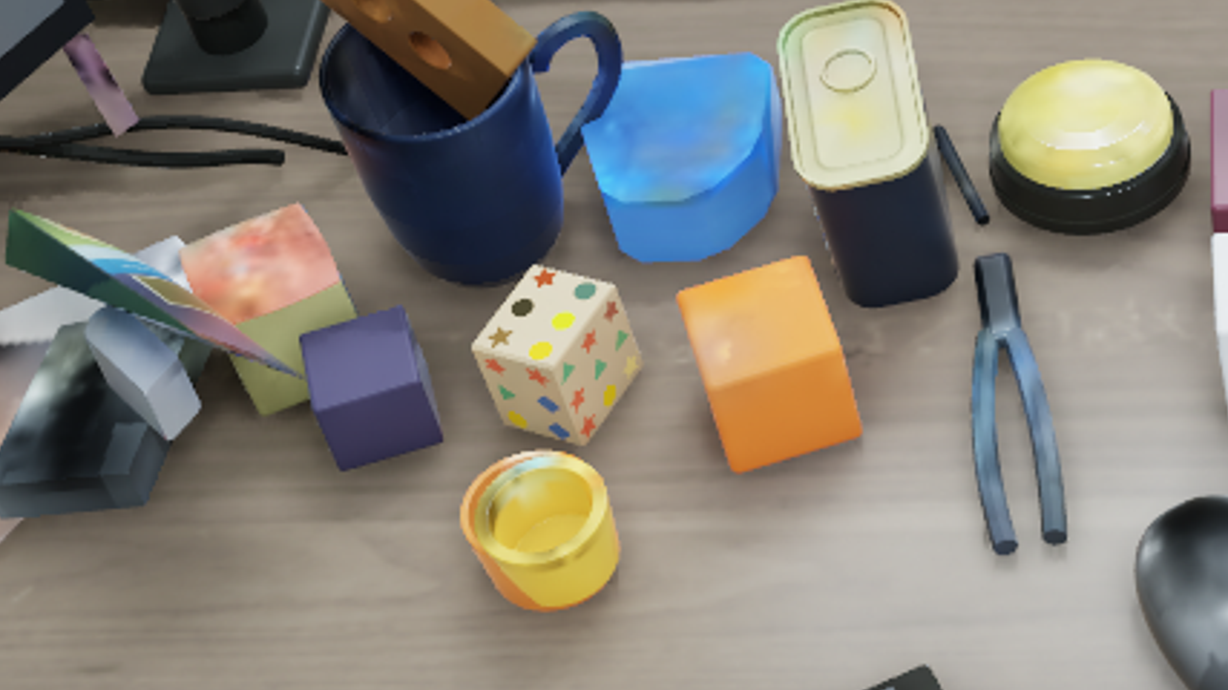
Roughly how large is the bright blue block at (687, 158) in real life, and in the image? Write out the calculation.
Actual size ≈ 7.9 cm
Opposite edges: (592, 166), (779, 151)
Size in the image = √((779 - 592)² + (166 - 151)²) = 188 px
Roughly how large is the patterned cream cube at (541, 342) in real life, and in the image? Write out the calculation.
Actual size ≈ 6.1 cm
Opposite edges: (497, 311), (617, 396)
Size in the image = √((617 - 497)² + (396 - 311)²) = 147 px
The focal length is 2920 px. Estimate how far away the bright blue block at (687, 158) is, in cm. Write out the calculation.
Depth = focal length × actual size / size in the image = 2920 × 7.9 / 188 = 122.7 cm
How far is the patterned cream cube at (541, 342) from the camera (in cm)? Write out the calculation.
Depth = focal length × actual size / size in the image = 2920 × 6.1 / 147 = 121.2 cm
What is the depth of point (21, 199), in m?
1.319
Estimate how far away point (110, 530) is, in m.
1.185
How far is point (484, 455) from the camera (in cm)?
117.6
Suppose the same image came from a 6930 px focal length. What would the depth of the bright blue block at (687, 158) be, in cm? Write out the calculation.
Depth = focal length × actual size / size in the image = 6930 × 7.9 / 188 = 291.2 cm
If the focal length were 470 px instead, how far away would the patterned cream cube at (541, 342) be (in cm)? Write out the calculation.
Depth = focal length × actual size / size in the image = 470 × 6.1 / 147 = 19.5 cm
